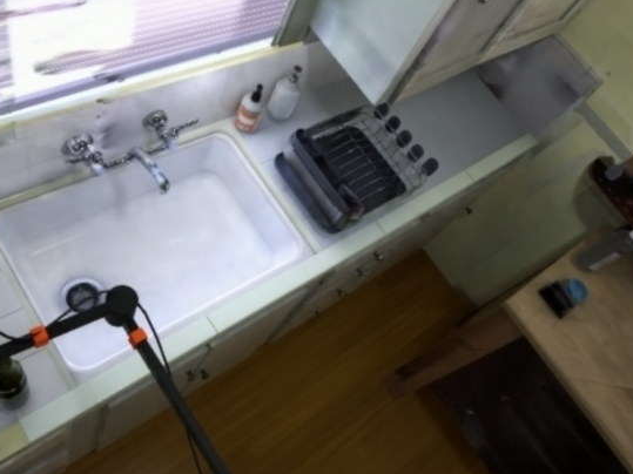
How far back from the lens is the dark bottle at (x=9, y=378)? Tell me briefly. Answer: Estimated at 1.06 meters.
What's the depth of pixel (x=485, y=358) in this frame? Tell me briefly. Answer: Roughly 2.03 meters from the viewpoint.
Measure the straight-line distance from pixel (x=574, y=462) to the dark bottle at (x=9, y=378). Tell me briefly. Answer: Roughly 1.70 meters.
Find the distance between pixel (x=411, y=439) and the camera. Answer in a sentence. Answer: It's roughly 2.50 meters from the lens.
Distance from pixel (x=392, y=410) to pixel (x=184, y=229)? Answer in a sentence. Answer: They're about 1.33 meters apart.
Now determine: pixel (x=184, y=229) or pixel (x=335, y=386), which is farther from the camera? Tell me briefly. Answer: Pixel (x=335, y=386), by depth.
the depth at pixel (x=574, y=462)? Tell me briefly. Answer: 1.90 meters, roughly.
